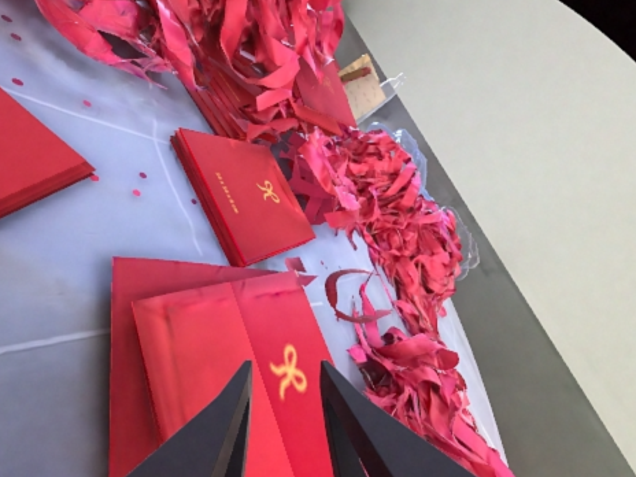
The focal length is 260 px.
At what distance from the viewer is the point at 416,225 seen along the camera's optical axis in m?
0.619

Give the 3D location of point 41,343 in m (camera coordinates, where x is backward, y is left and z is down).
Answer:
(-0.103, 0.133, 0.050)

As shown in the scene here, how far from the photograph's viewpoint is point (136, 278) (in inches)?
5.22

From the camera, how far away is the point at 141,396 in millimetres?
112

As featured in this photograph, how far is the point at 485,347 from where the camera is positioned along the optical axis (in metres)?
1.113

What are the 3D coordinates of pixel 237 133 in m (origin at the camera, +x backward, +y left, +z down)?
(-0.305, 0.102, -0.127)

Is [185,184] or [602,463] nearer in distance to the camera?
[185,184]

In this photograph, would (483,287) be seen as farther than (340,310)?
Yes

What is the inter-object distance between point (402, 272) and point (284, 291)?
40.0 centimetres

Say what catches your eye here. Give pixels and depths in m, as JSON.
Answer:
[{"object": "flat red packaging", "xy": [272, 228], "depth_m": 0.269}]

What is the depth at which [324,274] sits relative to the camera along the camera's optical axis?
35.3 centimetres

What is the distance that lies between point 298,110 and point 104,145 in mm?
252

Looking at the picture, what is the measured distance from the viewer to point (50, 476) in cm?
9.0

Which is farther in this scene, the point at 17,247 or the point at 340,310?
the point at 340,310

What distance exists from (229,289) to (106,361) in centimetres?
7.6

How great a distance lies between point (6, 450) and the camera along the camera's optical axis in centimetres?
8.2

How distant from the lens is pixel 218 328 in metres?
0.145

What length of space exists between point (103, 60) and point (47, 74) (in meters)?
0.041
